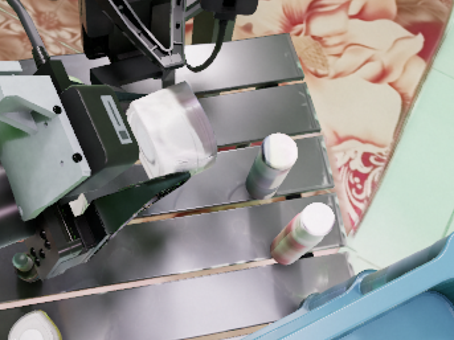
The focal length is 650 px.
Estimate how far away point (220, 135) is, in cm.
71.0
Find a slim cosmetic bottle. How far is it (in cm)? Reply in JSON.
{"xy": [285, 252], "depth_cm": 61.2}
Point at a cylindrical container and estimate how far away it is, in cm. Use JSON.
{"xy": [258, 177], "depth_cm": 62.5}
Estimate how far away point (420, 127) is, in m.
1.272
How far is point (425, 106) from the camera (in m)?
1.286
